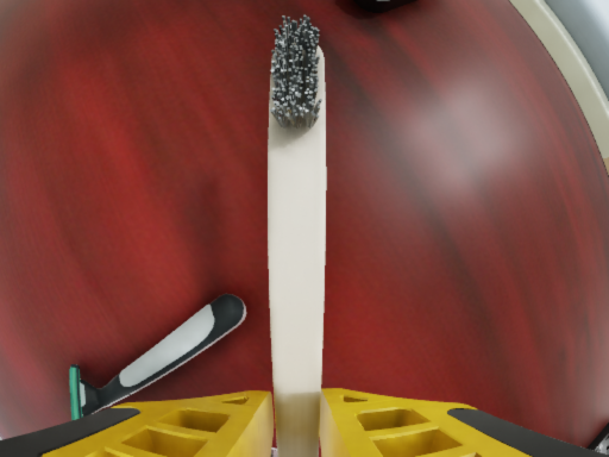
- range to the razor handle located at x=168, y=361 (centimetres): 10.4
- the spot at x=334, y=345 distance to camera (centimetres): 11.9
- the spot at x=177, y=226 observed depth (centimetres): 11.7
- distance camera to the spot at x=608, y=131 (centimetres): 61.6
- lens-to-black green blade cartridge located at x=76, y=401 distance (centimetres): 9.6
